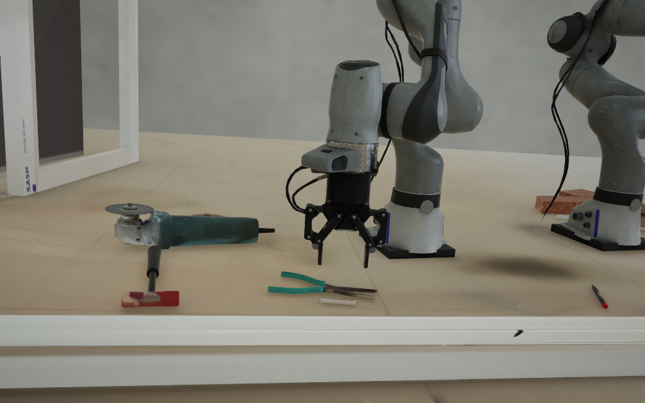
In camera coordinates, the teal angle grinder at [188, 227] has a depth of 1.22 metres.
Between the red headed mallet at [131, 302] and the teal handled pliers at [336, 290], the object deeper in the scene is the teal handled pliers.
Along the camera's viewing axis, pixel [442, 256] is 1.29 metres out.
In this image, the depth of pixel [252, 221] is roughly 1.29 metres.
The distance between the camera and pixel [394, 5] comes out to 0.95 metres.
From where the picture was taken, pixel [596, 218] is about 1.47 metres away.
Seen from the camera, pixel [22, 107] lies further off than pixel [126, 218] by about 0.40 metres.
The distance between the camera and pixel [429, 41] comes out to 0.94 metres.
